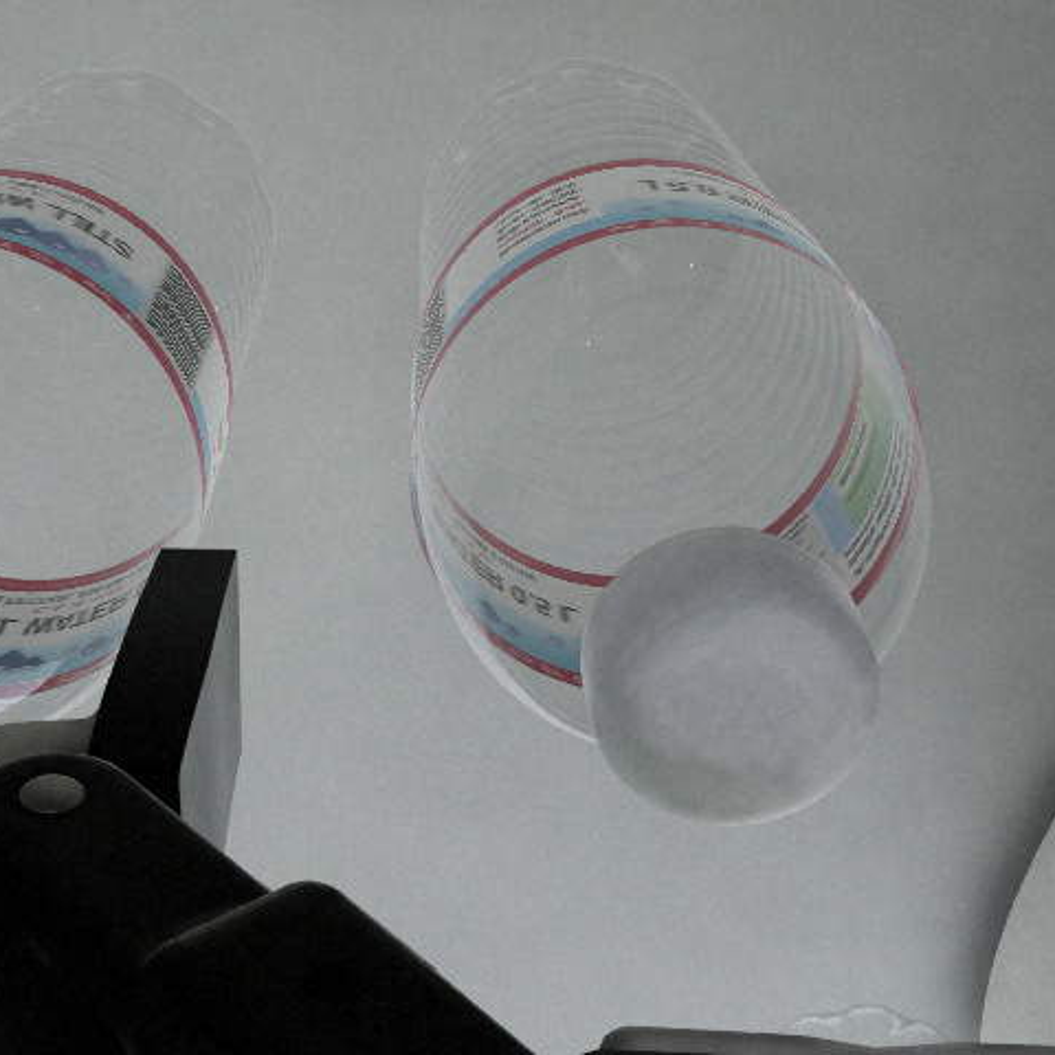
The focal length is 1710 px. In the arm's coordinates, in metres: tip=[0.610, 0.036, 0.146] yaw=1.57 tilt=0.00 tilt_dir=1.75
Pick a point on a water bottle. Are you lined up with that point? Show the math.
Water bottle: pixel (565, 223)
Spot straight below the gripper: (559, 173)
Gap right in the image ≈ -0.009 m
Gap up in the image ≈ 0.021 m (measured in the arm's xy plane; from this camera angle, the point appears below the landing spot)
Image right, in the arm's axes = (cos(yaw), sin(yaw)) = (cos(1.57), sin(1.57)) = (0.001, 1.000)
Image up, in the arm's axes = (-sin(yaw), cos(yaw)) = (-1.000, 0.001)
Move = gap right * image right + gap up * image up = -0.009 * (0.001, 1.000) + 0.021 * (-1.000, 0.001) = (-0.021, -0.009) m
Target = tip + move = (0.610, 0.036) + (-0.021, -0.009) = (0.589, 0.027) m
Distance to move = sqrt((-0.021)^2 + (-0.009)^2) = 0.023 m
Lined up (within 0.02 m)? 0.023 >= 0.02, so no
